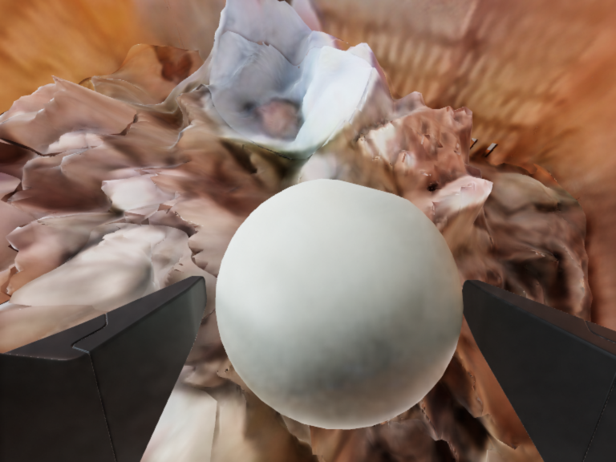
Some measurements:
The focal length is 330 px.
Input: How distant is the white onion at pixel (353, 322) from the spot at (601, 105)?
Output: about 236 mm
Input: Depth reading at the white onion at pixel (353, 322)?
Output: about 72 mm
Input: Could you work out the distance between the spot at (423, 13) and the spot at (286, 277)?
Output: about 184 mm
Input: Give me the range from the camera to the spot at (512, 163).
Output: about 267 mm
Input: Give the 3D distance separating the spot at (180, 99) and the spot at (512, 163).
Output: about 252 mm
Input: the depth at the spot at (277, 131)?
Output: about 195 mm
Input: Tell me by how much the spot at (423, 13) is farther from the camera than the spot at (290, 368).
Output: about 108 mm
